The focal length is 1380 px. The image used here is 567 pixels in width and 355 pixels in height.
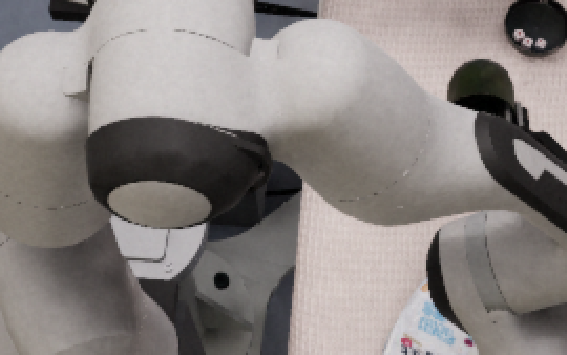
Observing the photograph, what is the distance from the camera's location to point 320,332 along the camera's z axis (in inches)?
60.85

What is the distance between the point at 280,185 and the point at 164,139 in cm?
152.4

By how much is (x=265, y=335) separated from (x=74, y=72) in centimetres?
138.4

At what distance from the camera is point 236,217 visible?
7.647ft

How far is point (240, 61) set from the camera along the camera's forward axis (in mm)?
922

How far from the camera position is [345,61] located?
0.92m

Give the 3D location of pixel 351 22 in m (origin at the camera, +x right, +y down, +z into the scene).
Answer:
(0.084, -0.192, 1.698)

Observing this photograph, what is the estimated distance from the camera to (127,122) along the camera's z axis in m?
0.88

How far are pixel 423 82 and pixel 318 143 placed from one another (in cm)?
74.7

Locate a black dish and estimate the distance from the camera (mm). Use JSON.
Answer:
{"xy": [534, 11], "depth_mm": 1683}

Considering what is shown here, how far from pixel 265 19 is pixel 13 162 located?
1.57 m

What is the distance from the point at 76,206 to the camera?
103.7cm

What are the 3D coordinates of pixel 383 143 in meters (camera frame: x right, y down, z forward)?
(0.069, -0.023, 0.949)

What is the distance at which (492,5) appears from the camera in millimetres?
1698

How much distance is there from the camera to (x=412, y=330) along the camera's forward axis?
150.7 cm
